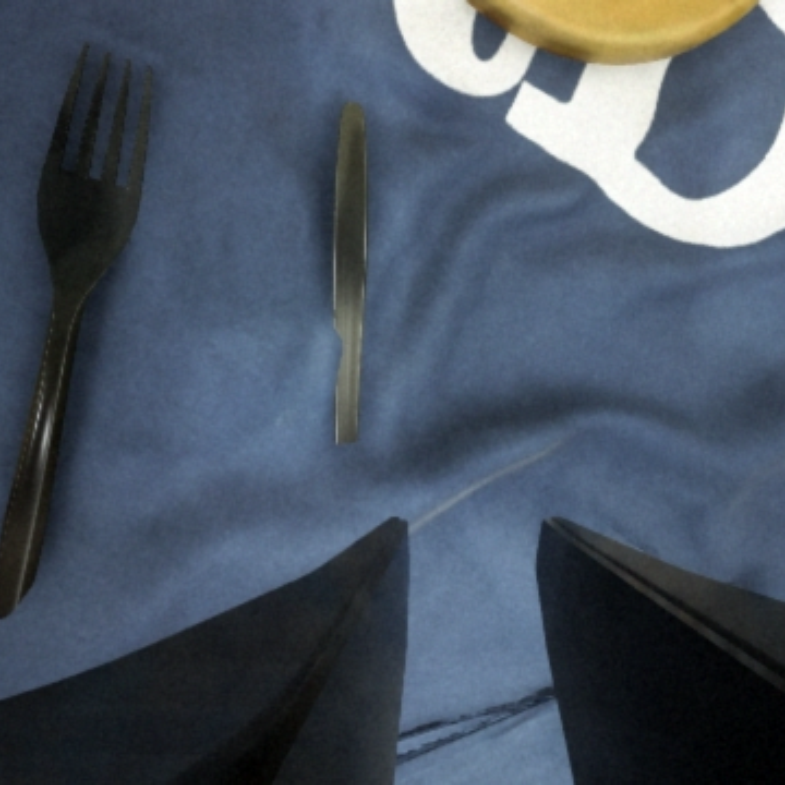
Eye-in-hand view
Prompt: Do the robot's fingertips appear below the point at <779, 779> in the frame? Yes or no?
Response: No.

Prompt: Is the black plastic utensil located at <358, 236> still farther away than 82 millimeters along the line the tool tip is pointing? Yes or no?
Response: Yes.

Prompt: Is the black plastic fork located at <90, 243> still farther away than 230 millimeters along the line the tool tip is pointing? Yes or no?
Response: No.

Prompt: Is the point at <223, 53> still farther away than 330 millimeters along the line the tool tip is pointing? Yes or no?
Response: No.

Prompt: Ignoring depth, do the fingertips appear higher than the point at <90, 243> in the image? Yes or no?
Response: No.

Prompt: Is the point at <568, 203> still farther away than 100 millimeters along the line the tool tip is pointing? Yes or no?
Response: Yes.

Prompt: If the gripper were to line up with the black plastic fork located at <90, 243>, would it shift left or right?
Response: left

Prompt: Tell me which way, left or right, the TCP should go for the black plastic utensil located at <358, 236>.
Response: left

